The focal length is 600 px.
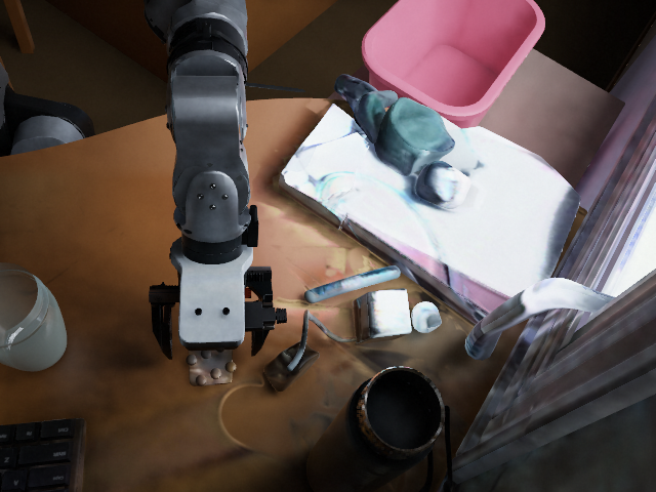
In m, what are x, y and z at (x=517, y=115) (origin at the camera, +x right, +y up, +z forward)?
(0.322, 0.223, 1.023)

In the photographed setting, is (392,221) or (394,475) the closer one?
(394,475)

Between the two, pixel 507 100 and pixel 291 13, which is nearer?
pixel 507 100

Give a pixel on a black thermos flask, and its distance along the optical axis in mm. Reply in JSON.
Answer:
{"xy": [357, 442], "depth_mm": 372}

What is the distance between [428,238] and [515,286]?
4.05 inches

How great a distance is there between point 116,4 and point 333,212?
1252mm

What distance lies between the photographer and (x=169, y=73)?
0.433 meters

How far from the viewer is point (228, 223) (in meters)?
0.451

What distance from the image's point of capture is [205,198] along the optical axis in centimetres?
43.5

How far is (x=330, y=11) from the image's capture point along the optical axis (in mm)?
1981

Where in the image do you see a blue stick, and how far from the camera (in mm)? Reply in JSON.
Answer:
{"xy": [374, 278], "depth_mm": 628}

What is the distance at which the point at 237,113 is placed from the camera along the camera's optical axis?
40.8 centimetres

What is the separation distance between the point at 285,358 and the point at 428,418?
193 millimetres

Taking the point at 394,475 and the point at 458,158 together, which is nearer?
the point at 394,475

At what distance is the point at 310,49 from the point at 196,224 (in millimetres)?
1548

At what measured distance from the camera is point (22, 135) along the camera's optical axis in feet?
2.387

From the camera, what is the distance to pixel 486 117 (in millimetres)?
1008

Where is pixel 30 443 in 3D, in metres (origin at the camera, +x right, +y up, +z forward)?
(-0.243, -0.161, 0.490)

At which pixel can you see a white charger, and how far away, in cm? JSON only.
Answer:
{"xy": [385, 310], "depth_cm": 59.3}

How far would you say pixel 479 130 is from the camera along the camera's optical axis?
73.7 centimetres
